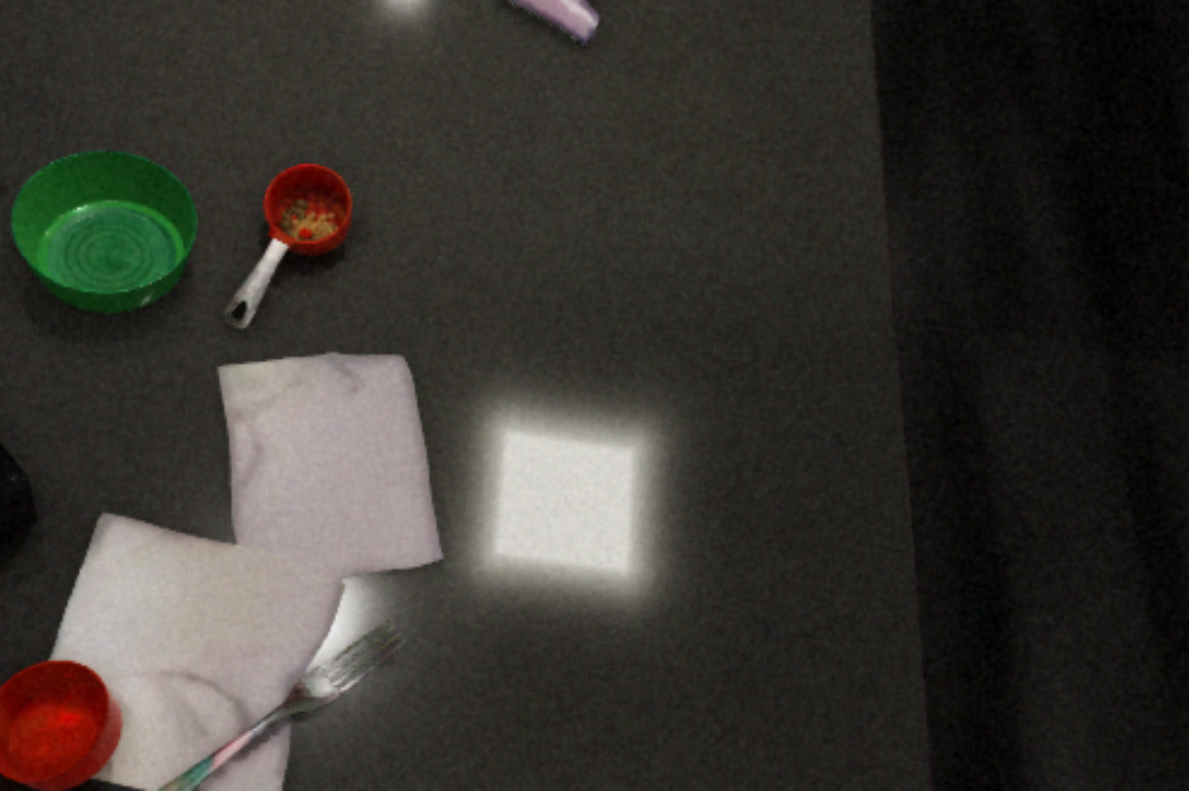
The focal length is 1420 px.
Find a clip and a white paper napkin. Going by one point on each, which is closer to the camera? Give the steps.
Clip: at (577, 22), depth ≈ 123.4 cm
White paper napkin: at (302, 449), depth ≈ 97.9 cm
Depths: 97.9 < 123.4
Closer: white paper napkin
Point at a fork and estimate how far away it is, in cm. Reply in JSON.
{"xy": [312, 686], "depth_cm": 90.1}
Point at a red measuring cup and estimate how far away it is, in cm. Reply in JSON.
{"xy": [39, 727], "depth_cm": 84.0}
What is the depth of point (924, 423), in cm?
228.3
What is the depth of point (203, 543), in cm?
92.7
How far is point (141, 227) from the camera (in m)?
1.031
